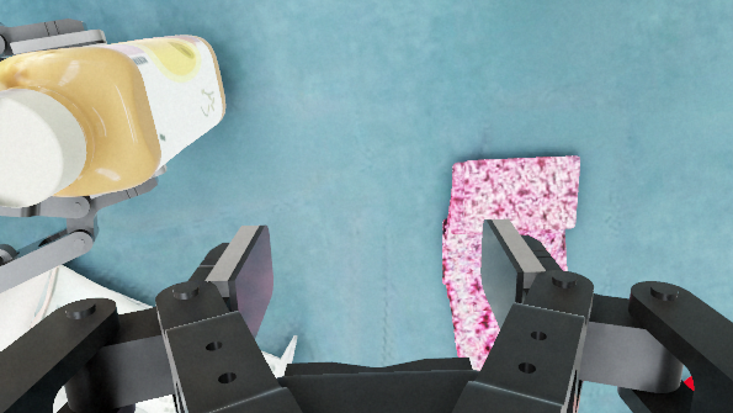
Laterally, the spot at (556, 224) lies away from the gripper tips by 0.138 meters to the right.
Distance from the fingertips to the pink mottled strip at (458, 241): 0.267 meters.
Distance from the claw tips to the spot at (325, 176) is estimated at 0.254 meters.
The approach depth from the fingertips to the spot at (556, 224) is about 0.235 meters.
